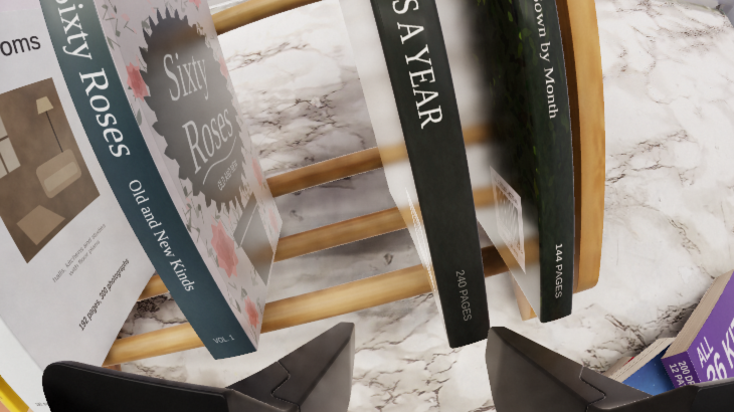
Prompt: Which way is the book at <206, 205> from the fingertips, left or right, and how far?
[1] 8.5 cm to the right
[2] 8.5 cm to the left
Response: 2

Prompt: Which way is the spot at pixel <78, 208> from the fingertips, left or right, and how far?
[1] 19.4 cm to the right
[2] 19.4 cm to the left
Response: 2

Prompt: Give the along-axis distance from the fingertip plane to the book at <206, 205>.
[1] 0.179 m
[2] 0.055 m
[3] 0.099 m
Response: 2

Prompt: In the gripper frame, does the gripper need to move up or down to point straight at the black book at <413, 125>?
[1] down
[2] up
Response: 2

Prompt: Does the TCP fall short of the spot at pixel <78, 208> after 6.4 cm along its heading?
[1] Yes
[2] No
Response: 1

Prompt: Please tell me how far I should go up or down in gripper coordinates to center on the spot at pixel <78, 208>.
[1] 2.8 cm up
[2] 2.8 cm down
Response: 1

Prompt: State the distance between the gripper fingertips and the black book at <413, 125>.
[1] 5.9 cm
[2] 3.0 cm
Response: 1

